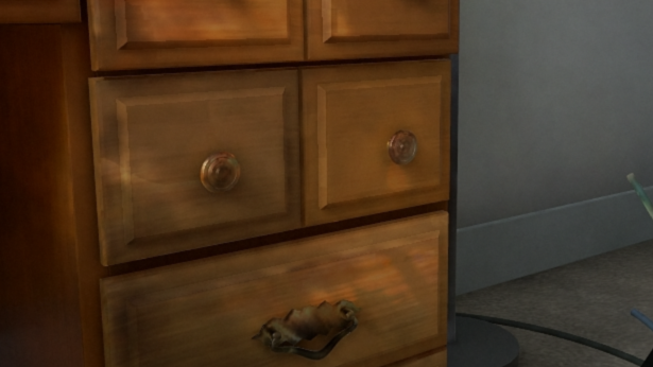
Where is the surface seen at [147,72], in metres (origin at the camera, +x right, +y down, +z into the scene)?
(-0.140, -0.087, 0.610)

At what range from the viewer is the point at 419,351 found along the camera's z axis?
79.7 centimetres

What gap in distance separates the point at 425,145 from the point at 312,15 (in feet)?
0.591

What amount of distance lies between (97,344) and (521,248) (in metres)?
1.212

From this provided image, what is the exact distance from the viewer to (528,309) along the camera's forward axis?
151.8 centimetres

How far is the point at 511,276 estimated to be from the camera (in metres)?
1.675

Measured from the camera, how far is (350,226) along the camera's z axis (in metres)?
0.742

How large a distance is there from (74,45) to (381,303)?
0.367m

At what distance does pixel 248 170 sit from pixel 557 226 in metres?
1.240

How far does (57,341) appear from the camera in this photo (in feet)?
2.306

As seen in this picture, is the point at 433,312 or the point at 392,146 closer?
the point at 392,146

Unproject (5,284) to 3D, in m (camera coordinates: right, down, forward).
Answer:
(-0.362, 0.114, 0.908)

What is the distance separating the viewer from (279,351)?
677 millimetres

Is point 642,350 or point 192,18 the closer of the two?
point 192,18

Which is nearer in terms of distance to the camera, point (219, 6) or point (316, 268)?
point (219, 6)

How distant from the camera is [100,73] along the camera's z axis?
1.941 feet

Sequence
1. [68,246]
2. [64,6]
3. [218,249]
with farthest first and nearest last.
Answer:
1. [218,249]
2. [68,246]
3. [64,6]

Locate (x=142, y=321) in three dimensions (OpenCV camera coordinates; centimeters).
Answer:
(-14.3, 10.8, 62.3)

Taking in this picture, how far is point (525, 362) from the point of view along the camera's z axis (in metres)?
1.296

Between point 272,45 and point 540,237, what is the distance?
122.1cm

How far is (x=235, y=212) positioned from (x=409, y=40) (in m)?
0.224

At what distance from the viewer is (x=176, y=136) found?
607 mm

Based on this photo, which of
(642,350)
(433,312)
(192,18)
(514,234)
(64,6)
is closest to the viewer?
(64,6)
